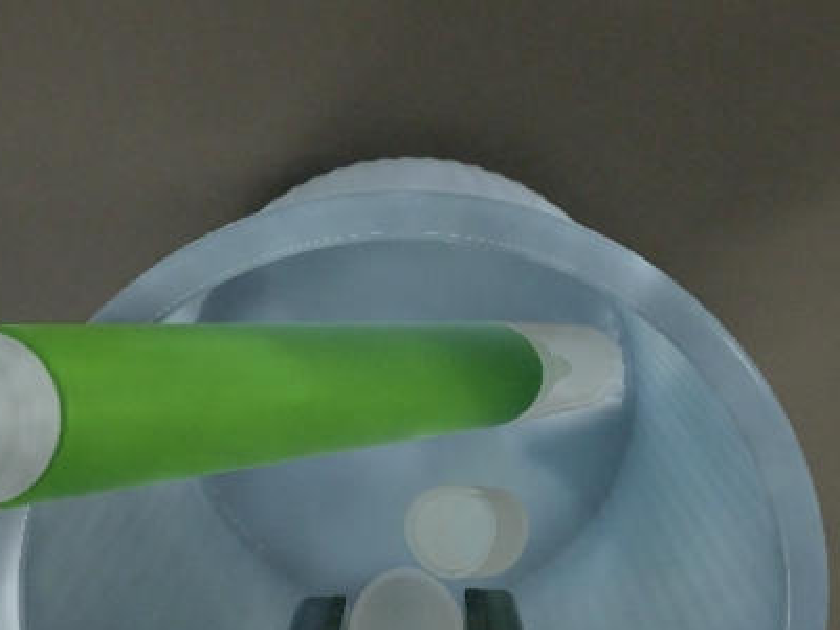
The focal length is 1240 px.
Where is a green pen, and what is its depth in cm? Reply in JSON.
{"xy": [109, 392], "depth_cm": 10.5}
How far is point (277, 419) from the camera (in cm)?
12.6
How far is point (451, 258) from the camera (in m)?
0.22
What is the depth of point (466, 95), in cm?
21.8
